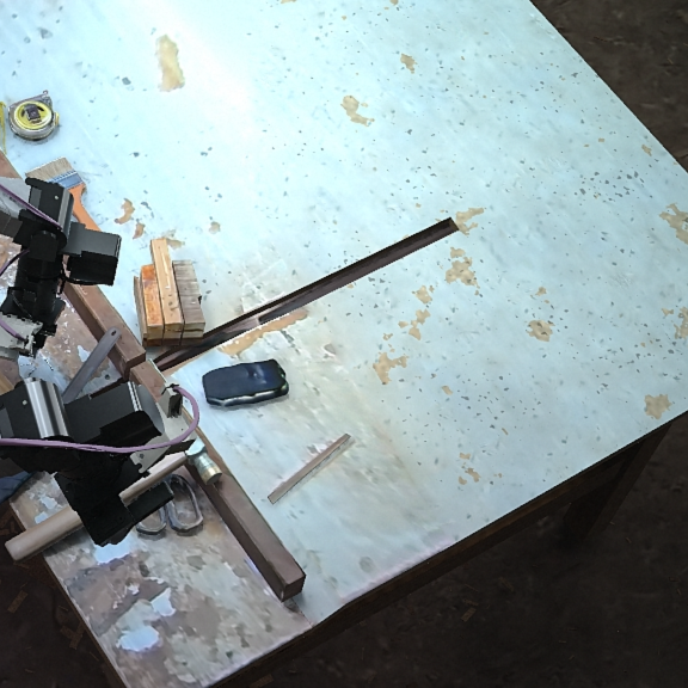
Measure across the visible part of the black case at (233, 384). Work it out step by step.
Actual size ≈ 11.7 cm
Opposite edges: (204, 389), (285, 377)
Apparent size = √((285 − 204)² + (389 − 377)²) = 82 px
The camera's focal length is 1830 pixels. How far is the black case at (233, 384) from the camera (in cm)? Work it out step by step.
Distance from the camera = focal length × actual size ÷ apparent size = 1830 × 11.7 ÷ 82 = 261.1 cm
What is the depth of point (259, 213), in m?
2.753
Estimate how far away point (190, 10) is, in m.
2.963
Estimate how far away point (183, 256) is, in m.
2.691
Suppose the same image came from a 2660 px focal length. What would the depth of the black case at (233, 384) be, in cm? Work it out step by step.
Distance from the camera = focal length × actual size ÷ apparent size = 2660 × 11.7 ÷ 82 = 379.5 cm
